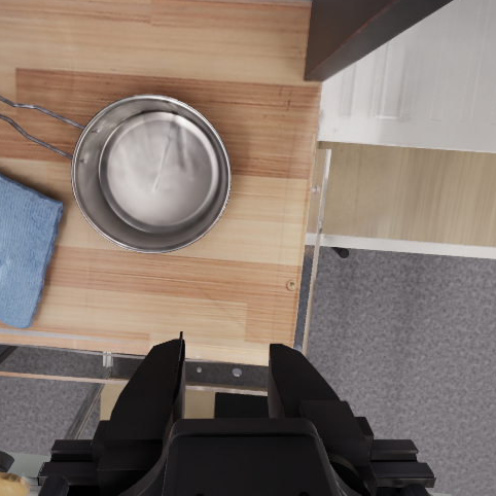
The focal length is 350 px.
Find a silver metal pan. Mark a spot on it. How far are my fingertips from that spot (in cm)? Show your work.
Where the fingertips would meet: pixel (225, 361), depth ≈ 13.6 cm
Silver metal pan: pixel (138, 173), depth ≈ 23.8 cm
Forward = object depth - fingertip depth = 23.8 - 13.6 = 10.2 cm
Right of the fingertips ≈ -5.5 cm
Down from the fingertips ≈ -8.1 cm
Total distance = √(forward² + right² + down²) = √(10.2² + (-5.5)² + (-8.1)²) = 14.1 cm
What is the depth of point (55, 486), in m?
0.09
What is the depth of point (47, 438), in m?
0.97
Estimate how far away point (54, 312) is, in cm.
25.8
